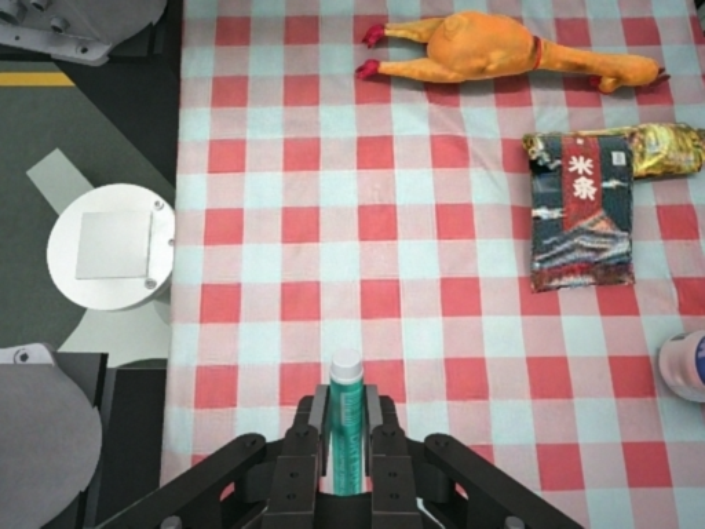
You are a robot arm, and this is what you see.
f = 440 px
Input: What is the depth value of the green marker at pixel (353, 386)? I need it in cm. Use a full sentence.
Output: The green marker at pixel (353, 386) lies at roughly 18.6 centimetres from the camera.
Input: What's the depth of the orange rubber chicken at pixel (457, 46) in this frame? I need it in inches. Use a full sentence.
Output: The orange rubber chicken at pixel (457, 46) has a depth from the camera of 17.8 inches.
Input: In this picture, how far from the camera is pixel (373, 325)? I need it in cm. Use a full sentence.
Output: Along the camera's viewing axis, pixel (373, 325) is 43.8 centimetres out.
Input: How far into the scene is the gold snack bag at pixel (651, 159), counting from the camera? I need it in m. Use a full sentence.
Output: Seen from the camera, the gold snack bag at pixel (651, 159) lies at a depth of 0.457 metres.
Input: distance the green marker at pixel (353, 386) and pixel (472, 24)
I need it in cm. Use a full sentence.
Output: The direct distance between the green marker at pixel (353, 386) and pixel (472, 24) works out to 41.5 centimetres.
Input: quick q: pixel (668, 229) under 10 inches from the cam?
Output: no
